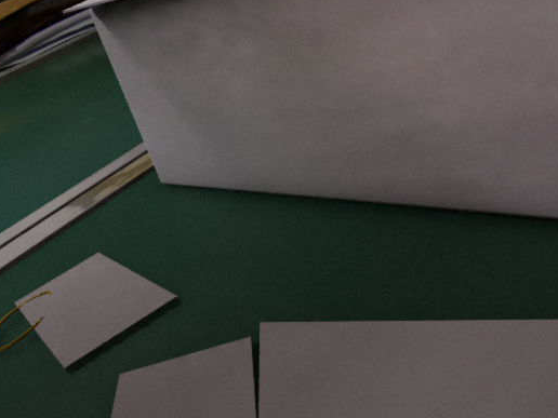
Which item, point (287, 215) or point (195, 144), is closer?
point (287, 215)

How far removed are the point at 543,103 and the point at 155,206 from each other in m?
0.186

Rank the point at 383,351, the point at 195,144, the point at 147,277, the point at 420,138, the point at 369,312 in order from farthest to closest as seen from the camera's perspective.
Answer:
the point at 195,144 > the point at 147,277 > the point at 420,138 > the point at 369,312 > the point at 383,351

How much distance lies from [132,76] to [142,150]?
0.090 meters

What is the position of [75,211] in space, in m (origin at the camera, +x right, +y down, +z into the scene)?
(-0.106, 0.001, 0.334)

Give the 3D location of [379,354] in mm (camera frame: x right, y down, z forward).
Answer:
(26, 38, 173)

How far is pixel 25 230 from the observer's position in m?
0.331

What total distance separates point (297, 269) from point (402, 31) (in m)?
0.084

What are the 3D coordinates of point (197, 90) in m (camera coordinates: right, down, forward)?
(-0.035, -0.051, 0.279)

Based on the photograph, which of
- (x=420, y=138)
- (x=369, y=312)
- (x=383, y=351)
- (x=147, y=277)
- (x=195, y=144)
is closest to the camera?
(x=383, y=351)

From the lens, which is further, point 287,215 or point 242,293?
point 287,215

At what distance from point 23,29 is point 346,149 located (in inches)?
34.85

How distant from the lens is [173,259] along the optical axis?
0.261 meters

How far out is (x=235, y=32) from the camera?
248 millimetres

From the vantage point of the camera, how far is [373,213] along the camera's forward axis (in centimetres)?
24.6

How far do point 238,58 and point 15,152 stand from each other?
30.6cm

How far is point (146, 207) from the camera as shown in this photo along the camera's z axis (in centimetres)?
31.7

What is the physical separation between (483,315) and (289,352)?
5.4 cm

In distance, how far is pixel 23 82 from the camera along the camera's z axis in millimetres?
792

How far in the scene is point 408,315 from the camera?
188mm

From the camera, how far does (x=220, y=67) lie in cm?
26.3

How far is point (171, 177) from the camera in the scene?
0.327 meters
